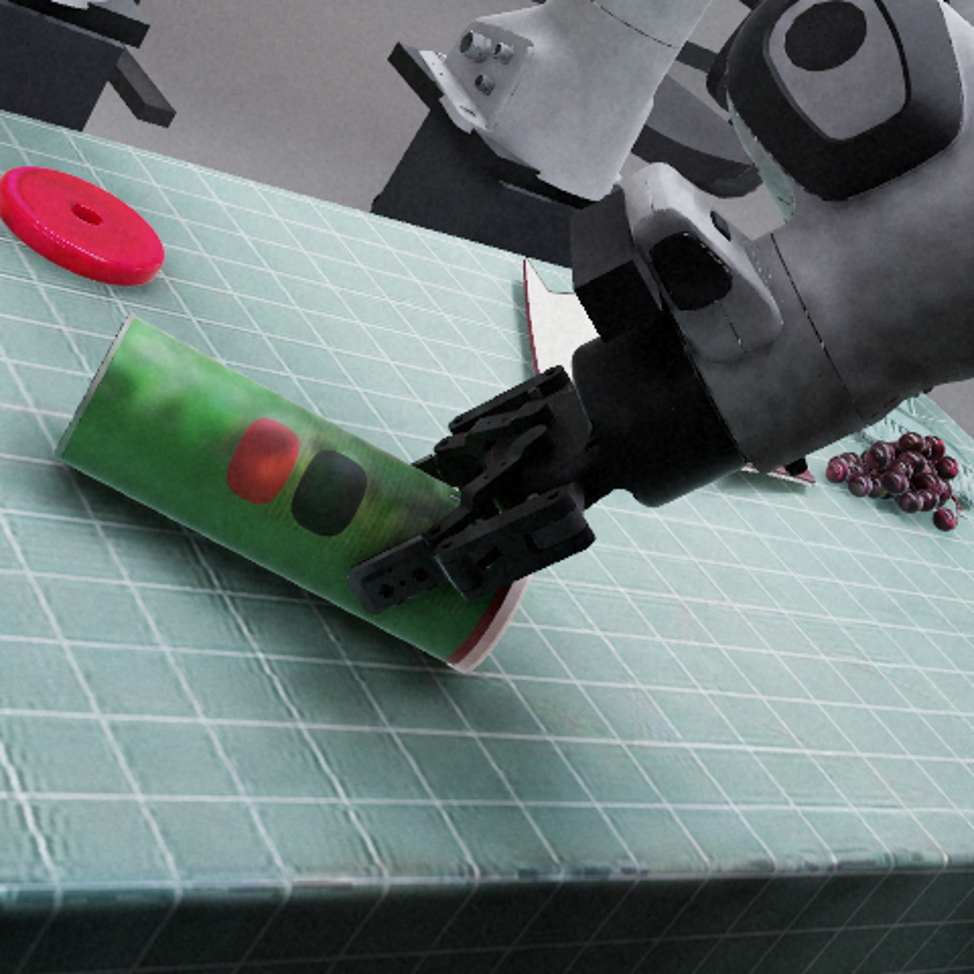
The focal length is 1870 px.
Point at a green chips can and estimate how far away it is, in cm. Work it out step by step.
Pixel: (169, 423)
Edge pixels: (258, 563), (333, 424)
Span in the image = √((333 - 258)² + (563 - 424)²) = 158 px
Real span ≈ 6.7 cm
Depth = focal length · real span / span in the image = 1870 · 6.7 / 158 = 79.3 cm
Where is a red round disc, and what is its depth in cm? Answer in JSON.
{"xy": [61, 232], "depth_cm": 96.0}
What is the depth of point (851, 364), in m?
0.71
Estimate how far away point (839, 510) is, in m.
1.29
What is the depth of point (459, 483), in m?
0.84
